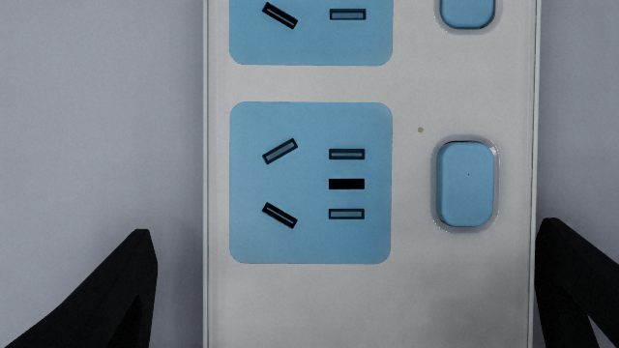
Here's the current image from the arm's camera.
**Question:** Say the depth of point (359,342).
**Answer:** about 128 mm

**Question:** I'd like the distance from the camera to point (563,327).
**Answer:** about 126 mm

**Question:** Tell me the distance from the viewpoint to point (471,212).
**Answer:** about 123 mm

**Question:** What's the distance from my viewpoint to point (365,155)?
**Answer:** about 126 mm

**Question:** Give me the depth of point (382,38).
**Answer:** about 125 mm

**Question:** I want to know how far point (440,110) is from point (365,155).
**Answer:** about 18 mm

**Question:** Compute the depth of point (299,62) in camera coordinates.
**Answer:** about 125 mm

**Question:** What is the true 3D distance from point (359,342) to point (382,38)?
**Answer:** about 65 mm

